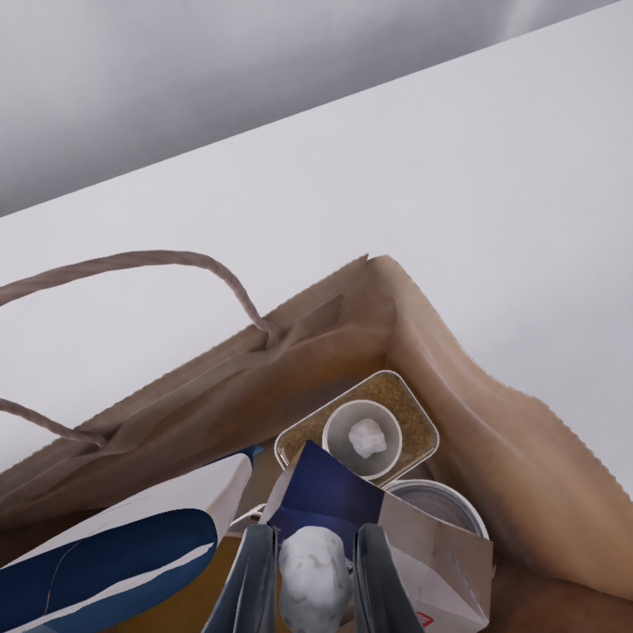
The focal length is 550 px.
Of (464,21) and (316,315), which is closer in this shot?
(316,315)

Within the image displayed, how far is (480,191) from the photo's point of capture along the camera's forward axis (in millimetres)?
490

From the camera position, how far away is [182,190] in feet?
1.58

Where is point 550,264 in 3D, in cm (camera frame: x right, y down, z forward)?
(19.9, -4.5, 47.1)

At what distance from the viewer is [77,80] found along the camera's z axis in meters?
0.52

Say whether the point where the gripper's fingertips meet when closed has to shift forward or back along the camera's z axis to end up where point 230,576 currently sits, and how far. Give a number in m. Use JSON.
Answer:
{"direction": "back", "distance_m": 0.019}

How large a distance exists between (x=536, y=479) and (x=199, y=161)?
391mm

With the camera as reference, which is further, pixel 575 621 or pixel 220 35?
pixel 220 35

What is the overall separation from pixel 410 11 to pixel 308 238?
310 millimetres

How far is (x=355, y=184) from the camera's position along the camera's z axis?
48.8cm

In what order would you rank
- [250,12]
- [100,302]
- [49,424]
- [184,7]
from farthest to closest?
[250,12] > [184,7] > [100,302] > [49,424]

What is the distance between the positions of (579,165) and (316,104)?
329 millimetres

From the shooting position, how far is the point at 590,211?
1.598 feet

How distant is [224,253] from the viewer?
466 millimetres

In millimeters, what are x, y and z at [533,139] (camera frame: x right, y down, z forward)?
(199, -162, 507)

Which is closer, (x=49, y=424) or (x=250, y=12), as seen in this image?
(x=49, y=424)

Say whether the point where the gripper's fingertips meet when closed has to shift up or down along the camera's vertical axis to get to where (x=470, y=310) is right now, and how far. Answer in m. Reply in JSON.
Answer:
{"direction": "up", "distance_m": 0.059}

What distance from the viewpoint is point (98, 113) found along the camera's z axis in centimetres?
56.6

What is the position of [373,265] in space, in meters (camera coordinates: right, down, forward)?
(0.021, -0.018, 0.201)

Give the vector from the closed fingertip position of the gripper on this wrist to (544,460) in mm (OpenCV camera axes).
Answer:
(80, -3, 69)

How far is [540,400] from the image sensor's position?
176 mm

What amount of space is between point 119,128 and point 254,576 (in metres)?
0.59

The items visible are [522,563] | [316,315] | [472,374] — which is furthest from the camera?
[522,563]

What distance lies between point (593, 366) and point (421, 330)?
0.983 ft

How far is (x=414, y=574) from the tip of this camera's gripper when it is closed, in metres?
0.12

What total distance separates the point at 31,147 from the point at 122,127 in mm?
94

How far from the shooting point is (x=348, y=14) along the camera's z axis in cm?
56.6
